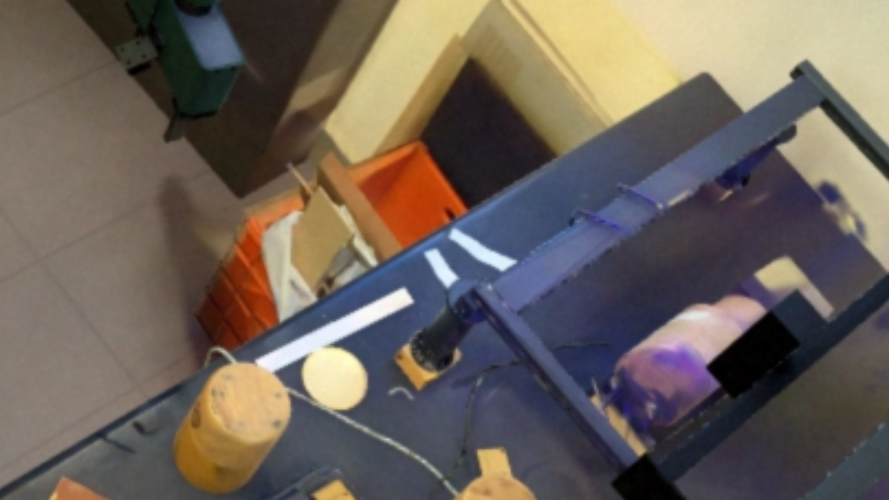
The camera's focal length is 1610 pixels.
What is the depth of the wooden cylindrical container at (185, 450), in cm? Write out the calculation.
Real span ≈ 8.3 cm
Edges: (173, 440), (248, 481)
Apparent span = sqrt((248 - 173)^2 + (481 - 440)^2) = 85 px
Depth = focal length * real span / apparent span = 1610 * 8.3 / 85 = 157.2 cm
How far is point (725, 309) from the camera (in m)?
1.725
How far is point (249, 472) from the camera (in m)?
1.563
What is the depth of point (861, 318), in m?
1.652
